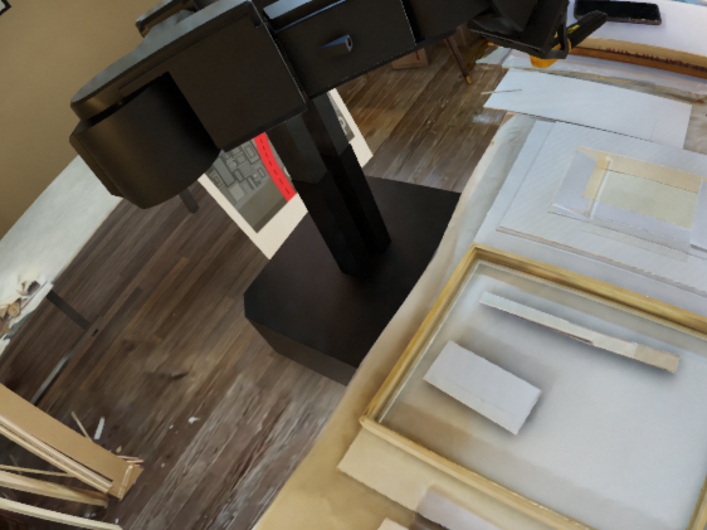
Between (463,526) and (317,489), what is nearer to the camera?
(463,526)

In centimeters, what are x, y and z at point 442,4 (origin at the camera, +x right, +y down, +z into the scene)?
(7.4, -20.9, 36.0)

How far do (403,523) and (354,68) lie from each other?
0.363 meters

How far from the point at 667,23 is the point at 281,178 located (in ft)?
4.378

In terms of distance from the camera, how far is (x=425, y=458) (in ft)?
1.210

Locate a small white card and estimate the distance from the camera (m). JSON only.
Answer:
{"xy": [511, 408], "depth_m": 0.373}

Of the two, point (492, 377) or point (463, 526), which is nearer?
point (463, 526)

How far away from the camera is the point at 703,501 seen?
272mm

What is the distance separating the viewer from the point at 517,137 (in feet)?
1.966

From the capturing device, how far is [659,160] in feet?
1.607

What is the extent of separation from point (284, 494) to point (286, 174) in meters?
1.440

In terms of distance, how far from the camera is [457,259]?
1.672 ft

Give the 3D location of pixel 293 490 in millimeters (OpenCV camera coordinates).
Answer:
(-50, 198, 404)

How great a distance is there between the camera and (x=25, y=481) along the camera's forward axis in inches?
44.61

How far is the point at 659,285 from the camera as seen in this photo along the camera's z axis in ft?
1.325

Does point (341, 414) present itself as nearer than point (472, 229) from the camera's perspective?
Yes

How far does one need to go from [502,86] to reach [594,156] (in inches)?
8.34

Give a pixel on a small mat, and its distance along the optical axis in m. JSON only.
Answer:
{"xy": [640, 225], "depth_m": 0.446}

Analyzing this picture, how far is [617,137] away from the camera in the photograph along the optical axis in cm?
53.2
